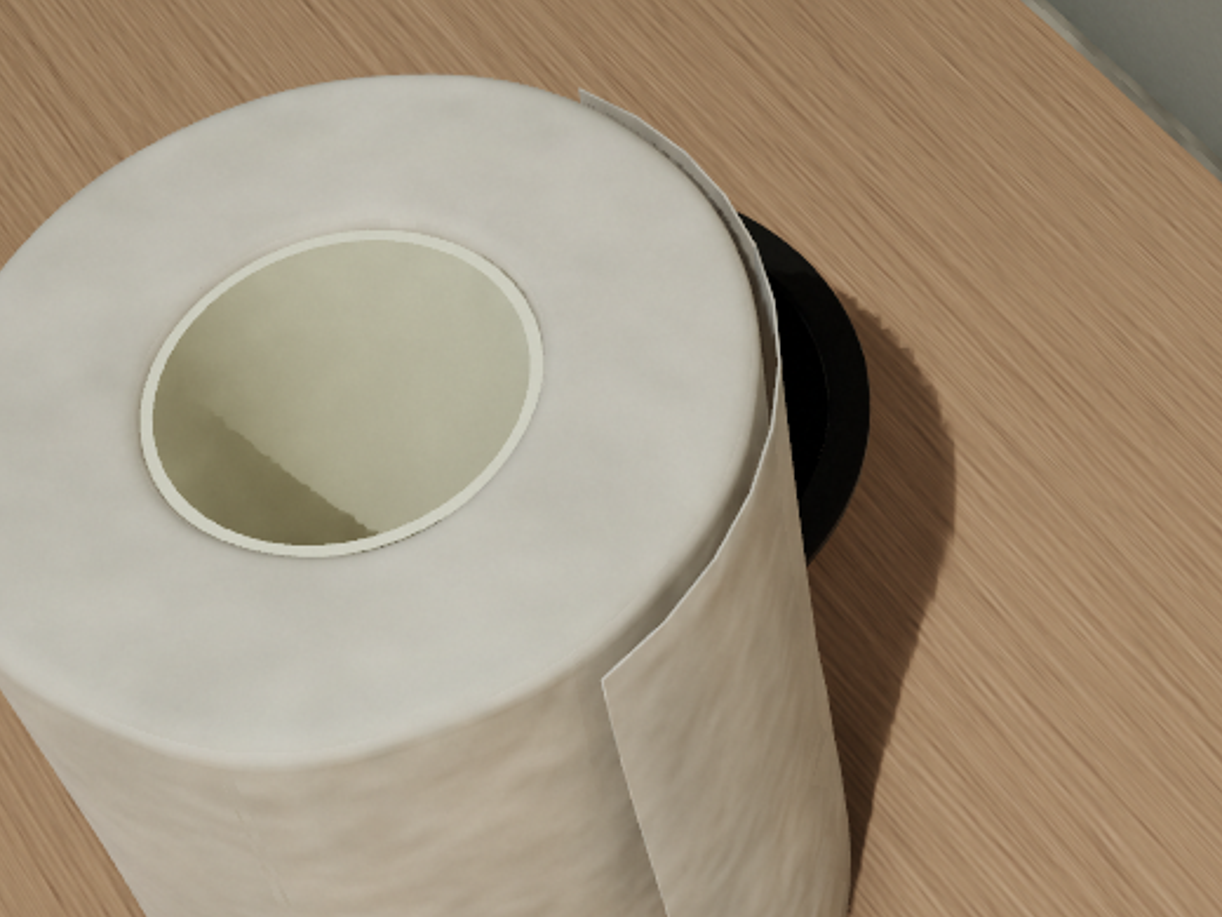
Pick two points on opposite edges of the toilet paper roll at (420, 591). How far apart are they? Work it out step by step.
Physical size ~ 7.9 cm
Edge pixels: (80, 810), (780, 362)
Size in the image = sqrt((780 - 80)**2 + (810 - 362)**2) = 831 px
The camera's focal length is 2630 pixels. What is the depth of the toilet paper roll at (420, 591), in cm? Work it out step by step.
Depth = focal length * physical size / size in the image = 2630 * 7.9 / 831 = 25.0 cm
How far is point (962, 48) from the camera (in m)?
0.41
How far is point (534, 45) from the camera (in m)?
0.41
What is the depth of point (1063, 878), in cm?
32.5
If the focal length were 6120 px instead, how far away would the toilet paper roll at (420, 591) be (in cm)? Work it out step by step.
Depth = focal length * physical size / size in the image = 6120 * 7.9 / 831 = 58.2 cm
